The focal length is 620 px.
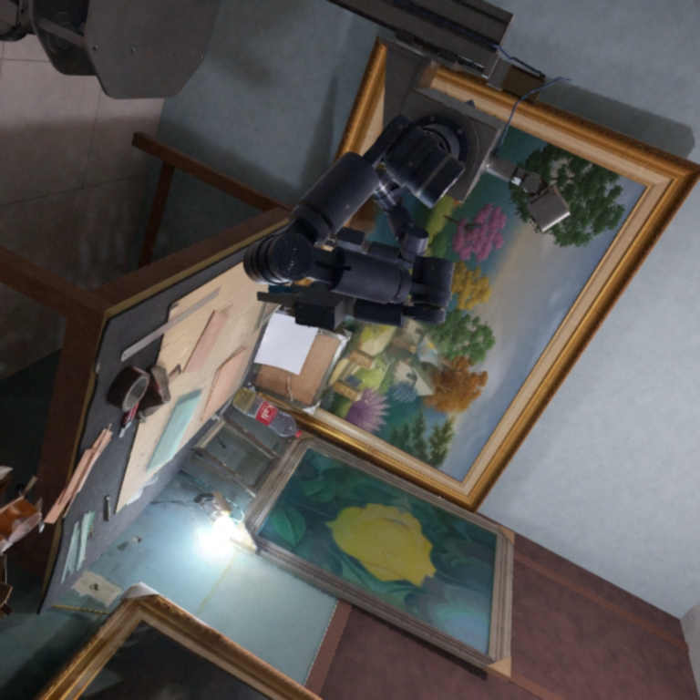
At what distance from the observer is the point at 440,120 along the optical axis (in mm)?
1260

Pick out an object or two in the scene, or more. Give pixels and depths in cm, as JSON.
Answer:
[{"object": "white sheet", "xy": [293, 349], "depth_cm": 256.6}, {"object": "glass pane", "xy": [172, 428], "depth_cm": 188.6}, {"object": "brown tape roll", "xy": [129, 382], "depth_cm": 137.6}]

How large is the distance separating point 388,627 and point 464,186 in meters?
1.497

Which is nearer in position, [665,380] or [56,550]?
[56,550]

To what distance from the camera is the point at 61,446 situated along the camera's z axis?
1487mm

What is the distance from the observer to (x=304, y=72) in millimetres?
2262

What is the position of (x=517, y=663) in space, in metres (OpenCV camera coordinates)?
(0.587, 1.102, 2.170)

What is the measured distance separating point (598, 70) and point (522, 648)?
200.3cm

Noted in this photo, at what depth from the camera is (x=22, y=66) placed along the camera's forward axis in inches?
68.08

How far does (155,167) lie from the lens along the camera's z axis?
259.1 centimetres

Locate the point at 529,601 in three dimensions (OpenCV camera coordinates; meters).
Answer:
(0.711, 0.996, 2.454)

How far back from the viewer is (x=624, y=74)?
1.976m

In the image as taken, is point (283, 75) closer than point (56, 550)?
No

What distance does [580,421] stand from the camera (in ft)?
8.168

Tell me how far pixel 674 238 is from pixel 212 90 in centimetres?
177.7

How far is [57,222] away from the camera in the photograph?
2.212 m

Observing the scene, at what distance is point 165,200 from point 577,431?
1909mm

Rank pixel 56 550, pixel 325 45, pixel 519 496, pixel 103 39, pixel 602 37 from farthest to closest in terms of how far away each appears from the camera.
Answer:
pixel 519 496, pixel 325 45, pixel 602 37, pixel 56 550, pixel 103 39
